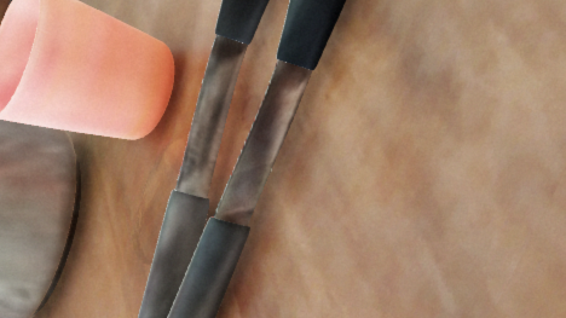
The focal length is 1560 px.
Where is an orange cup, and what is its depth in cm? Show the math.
Position in the image: (70, 52)
Opposite edges: (62, 129), (101, 12)
Span in pixels = √((101 − 62)² + (129 − 12)²) = 123 px
Actual span ≈ 6.5 cm
Distance from the camera = focal length × actual span / span in pixels = 1560 × 6.5 / 123 = 82.4 cm
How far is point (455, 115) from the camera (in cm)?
57.8
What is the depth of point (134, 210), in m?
0.841
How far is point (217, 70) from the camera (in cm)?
74.8
